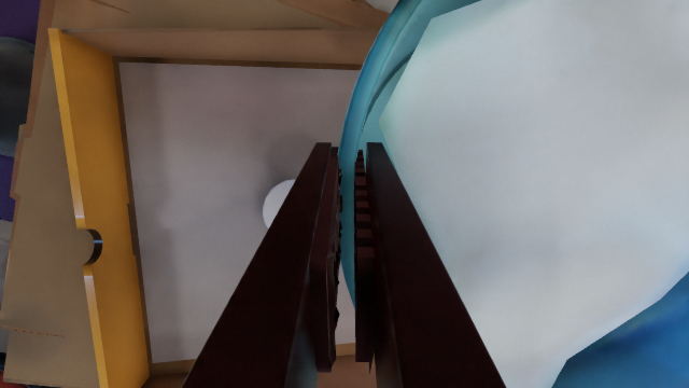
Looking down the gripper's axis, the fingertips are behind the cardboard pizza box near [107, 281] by 2.7 inches.
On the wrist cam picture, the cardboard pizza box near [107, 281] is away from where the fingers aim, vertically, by 4.1 inches down.
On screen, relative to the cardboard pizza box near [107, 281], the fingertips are higher.
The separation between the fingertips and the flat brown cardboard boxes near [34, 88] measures 9.8 inches.
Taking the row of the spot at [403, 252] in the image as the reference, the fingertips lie above it.
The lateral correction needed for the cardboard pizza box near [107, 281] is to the left.
